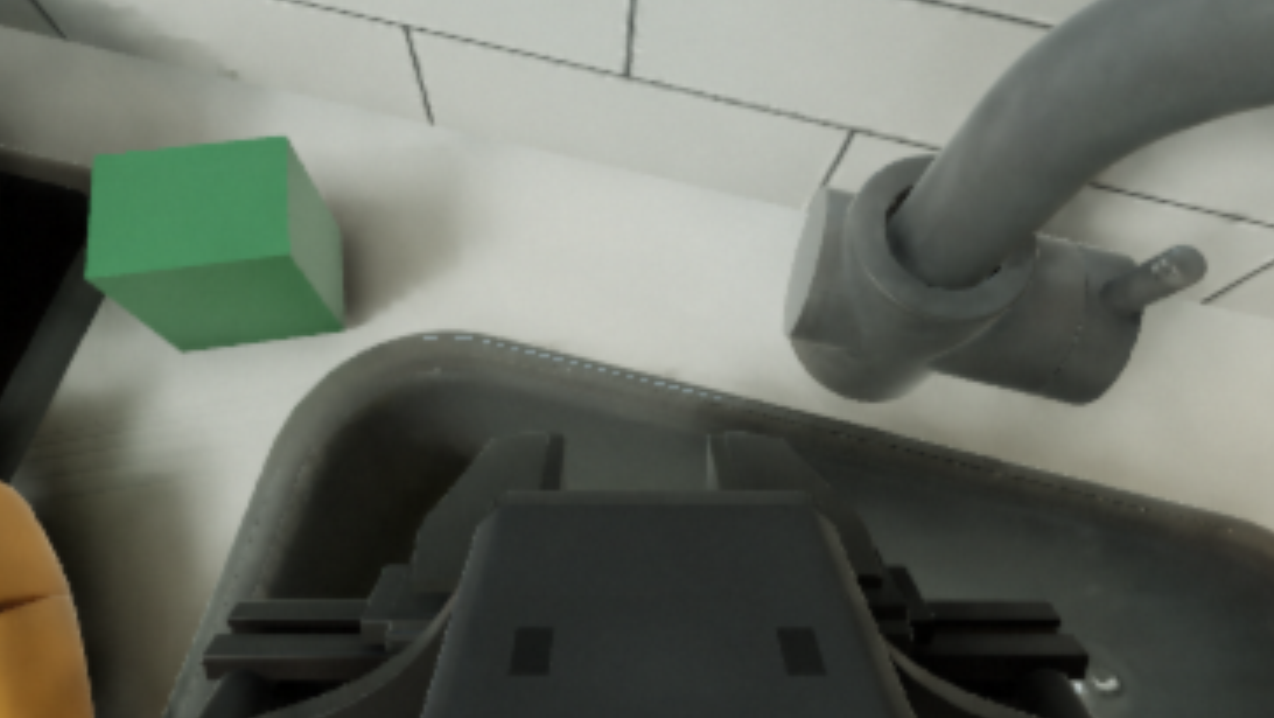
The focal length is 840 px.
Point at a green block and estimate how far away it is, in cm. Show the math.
Location: (246, 208)
Edges: (88, 259), (339, 231)
Size in pixels = sqrt((339 - 88)**2 + (259 - 231)**2) = 253 px
Actual size ~ 5.1 cm
Depth = focal length * actual size / size in pixels = 840 * 5.1 / 253 = 16.9 cm
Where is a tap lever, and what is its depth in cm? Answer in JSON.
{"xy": [1104, 351], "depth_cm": 15.7}
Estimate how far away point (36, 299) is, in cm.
18.8
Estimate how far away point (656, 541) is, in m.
0.060
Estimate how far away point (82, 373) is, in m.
0.186
